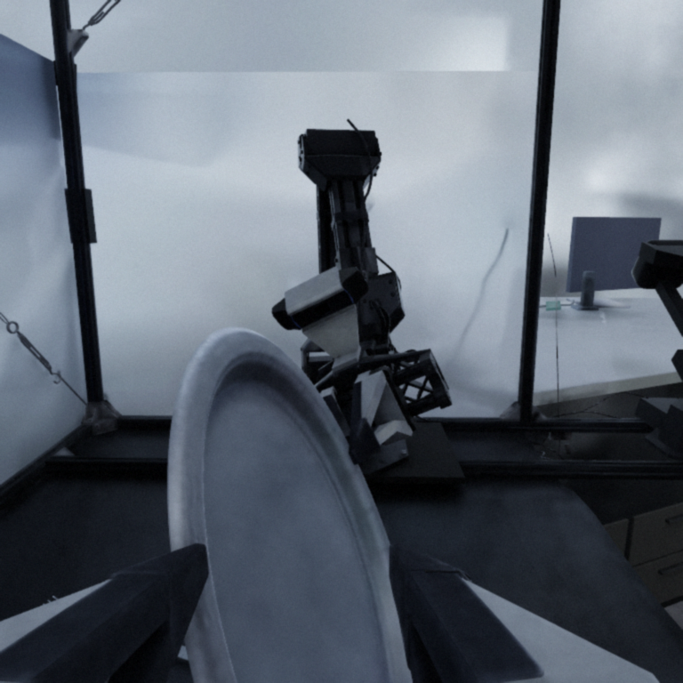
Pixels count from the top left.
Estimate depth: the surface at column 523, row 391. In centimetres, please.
92.4 centimetres

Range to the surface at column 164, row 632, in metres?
0.122 metres

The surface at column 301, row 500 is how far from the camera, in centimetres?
31.0 centimetres

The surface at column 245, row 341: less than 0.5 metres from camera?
yes

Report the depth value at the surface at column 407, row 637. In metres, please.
0.124 metres

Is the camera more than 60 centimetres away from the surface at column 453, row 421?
yes

